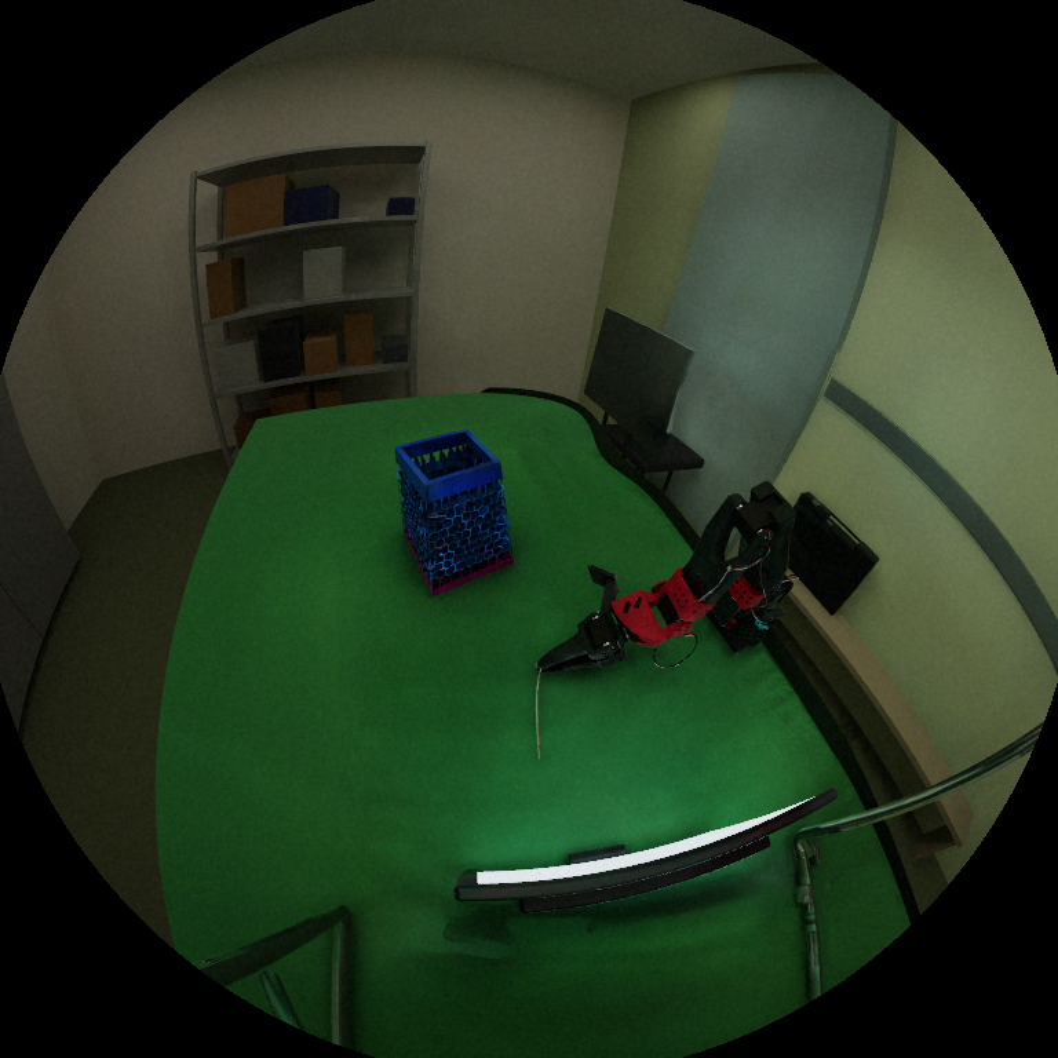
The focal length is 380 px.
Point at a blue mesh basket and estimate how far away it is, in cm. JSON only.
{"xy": [440, 499], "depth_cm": 40.8}
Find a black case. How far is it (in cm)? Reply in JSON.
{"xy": [831, 572], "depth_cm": 112.8}
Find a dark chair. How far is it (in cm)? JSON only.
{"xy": [655, 362], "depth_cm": 143.1}
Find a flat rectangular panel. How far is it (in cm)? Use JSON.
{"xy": [707, 853], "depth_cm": 13.7}
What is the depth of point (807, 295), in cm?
104.5
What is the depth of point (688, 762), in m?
0.340
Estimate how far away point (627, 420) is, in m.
1.690
